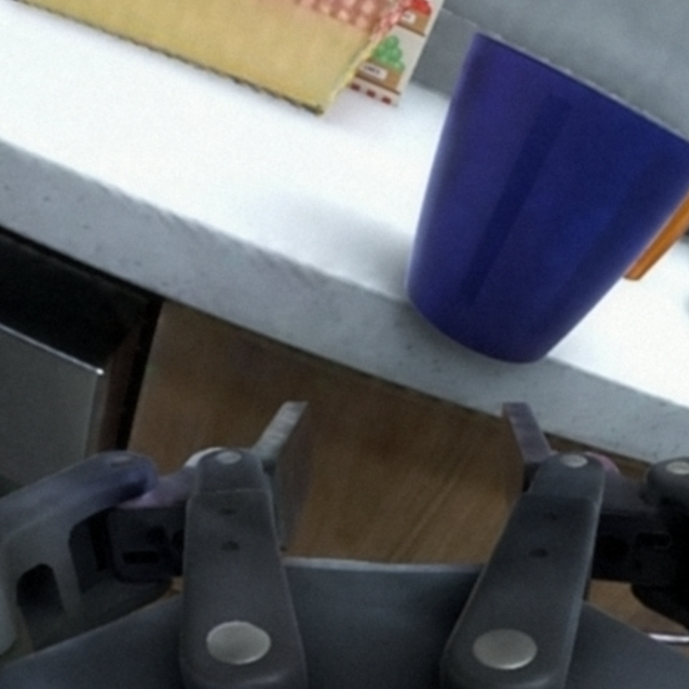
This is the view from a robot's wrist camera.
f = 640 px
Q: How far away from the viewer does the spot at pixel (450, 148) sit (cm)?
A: 16.2 cm
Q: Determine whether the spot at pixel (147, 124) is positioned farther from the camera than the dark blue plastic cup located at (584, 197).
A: yes
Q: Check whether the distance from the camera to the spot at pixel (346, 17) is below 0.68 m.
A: yes
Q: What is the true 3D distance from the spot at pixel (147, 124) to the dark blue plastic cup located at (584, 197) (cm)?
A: 17.2 cm
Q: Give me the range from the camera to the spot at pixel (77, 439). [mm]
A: 223 mm
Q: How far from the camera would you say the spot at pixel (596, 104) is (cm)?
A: 12.9 cm
